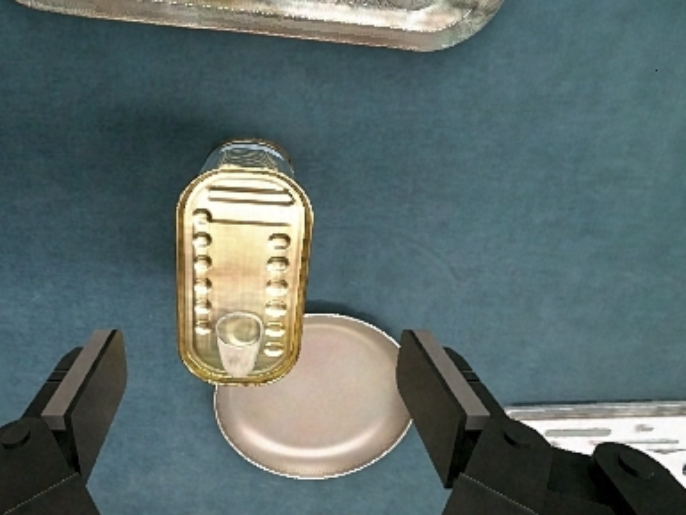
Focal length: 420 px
The z-distance from the camera to the can @ (x=245, y=309) is seventeen centimetres.
Pixel (x=175, y=6) lies at roughly eighteen centimetres from the camera.
The estimated depth of pixel (x=337, y=353) from the camera is thirty centimetres.
Pixel (x=34, y=408) and the can @ (x=245, y=309) are nine centimetres apart.
Between pixel (x=221, y=366) and pixel (x=34, y=408), the greater distance from the camera belongs to pixel (x=221, y=366).
As for pixel (x=658, y=412) and pixel (x=334, y=8), the farther away is pixel (x=658, y=412).
